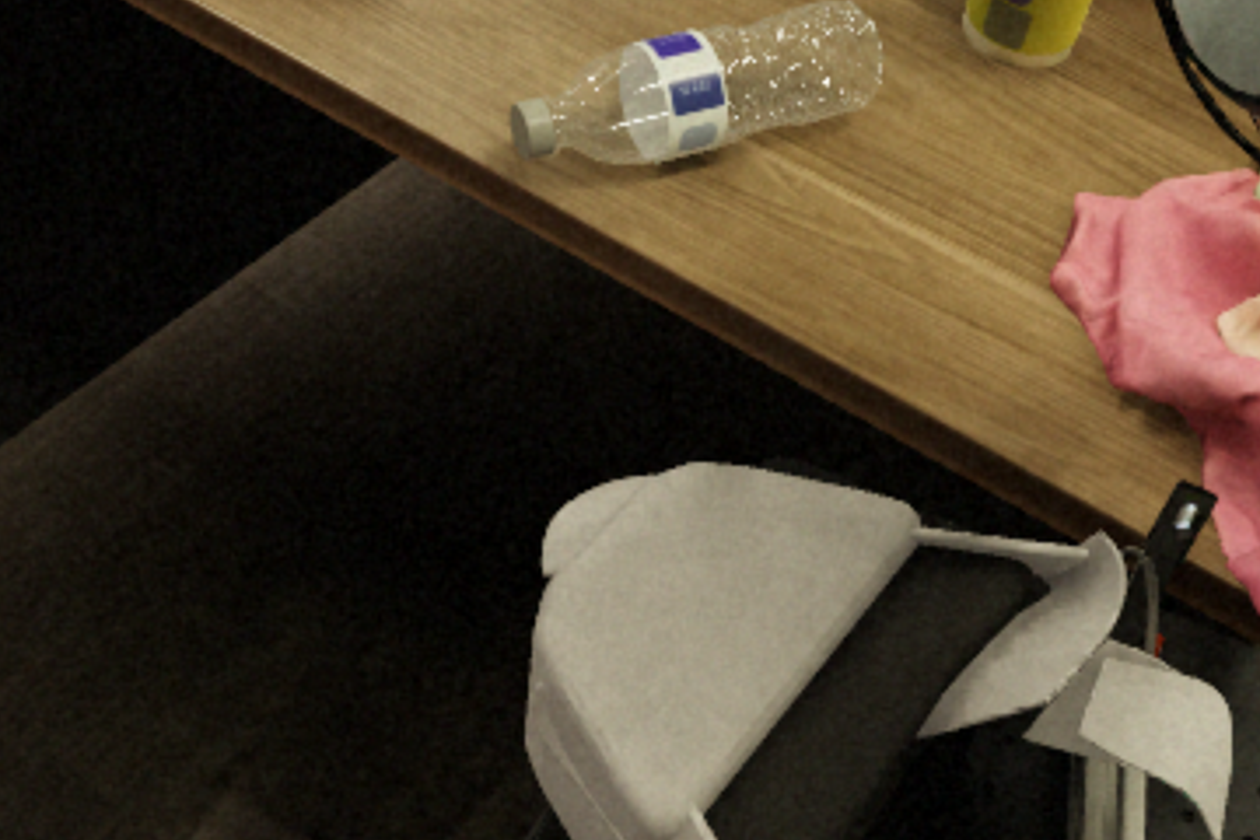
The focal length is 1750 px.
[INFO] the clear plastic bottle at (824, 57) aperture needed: 6.1 cm.
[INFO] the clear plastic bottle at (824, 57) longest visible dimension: 19.0 cm.
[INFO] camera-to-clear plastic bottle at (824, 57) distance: 94.7 cm.
